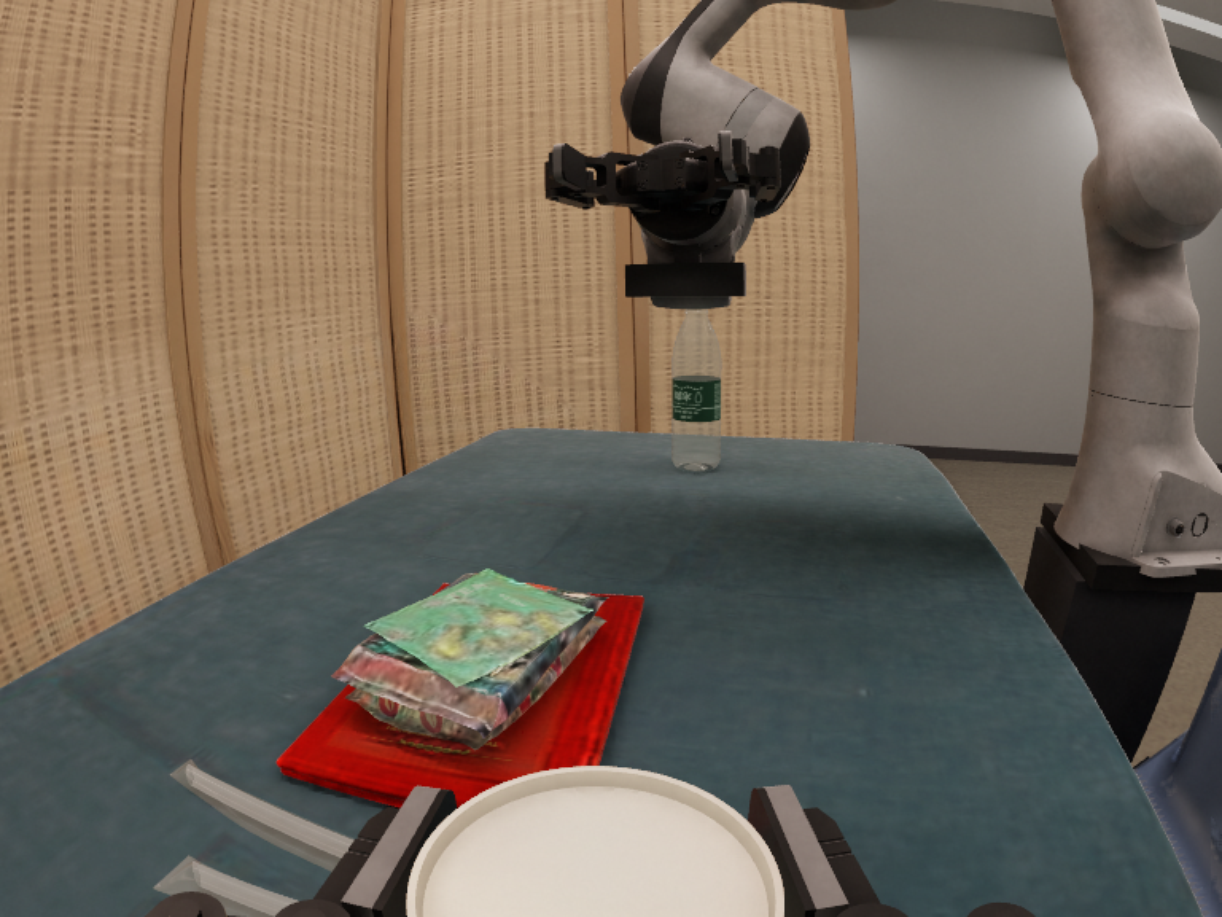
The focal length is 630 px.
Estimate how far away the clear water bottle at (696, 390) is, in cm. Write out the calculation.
True size ≈ 6.2 cm
Opposite edges: (671, 390), (720, 390)
Apparent size = 720 - 671 = 49 px
Distance from the camera = focal length × true size / apparent size = 630 × 6.2 / 49 = 79.7 cm
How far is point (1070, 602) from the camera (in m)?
0.44
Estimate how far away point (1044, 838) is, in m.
0.20
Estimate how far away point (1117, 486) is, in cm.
42.1
